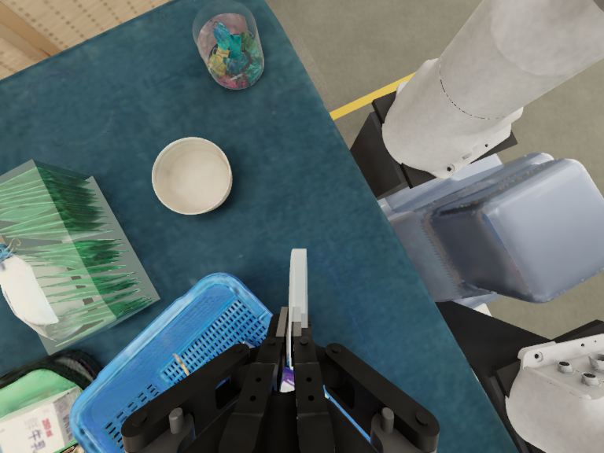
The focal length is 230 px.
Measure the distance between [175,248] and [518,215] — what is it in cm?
58.6

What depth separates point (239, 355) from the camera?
0.404 feet

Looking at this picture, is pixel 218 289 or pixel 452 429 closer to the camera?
pixel 218 289

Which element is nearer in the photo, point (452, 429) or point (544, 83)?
point (544, 83)

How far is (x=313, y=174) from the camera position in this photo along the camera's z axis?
1.313 feet

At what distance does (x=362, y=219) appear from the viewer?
39.6 cm

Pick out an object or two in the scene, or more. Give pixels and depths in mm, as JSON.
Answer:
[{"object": "blue basket", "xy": [193, 313], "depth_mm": 313}]

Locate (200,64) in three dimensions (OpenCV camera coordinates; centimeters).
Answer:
(-18.3, -29.5, 41.2)

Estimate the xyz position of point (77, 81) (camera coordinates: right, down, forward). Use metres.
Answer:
(-0.404, -0.261, 0.408)

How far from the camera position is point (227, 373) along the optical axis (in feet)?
0.38

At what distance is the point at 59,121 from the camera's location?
1.322ft

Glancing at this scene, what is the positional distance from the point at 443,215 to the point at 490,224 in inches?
4.35

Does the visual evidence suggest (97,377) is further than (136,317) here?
No

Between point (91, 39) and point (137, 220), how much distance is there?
34.7cm

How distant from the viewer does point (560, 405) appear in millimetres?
314

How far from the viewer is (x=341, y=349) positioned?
128mm

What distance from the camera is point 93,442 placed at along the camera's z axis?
27.3 cm

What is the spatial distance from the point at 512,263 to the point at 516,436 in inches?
11.17
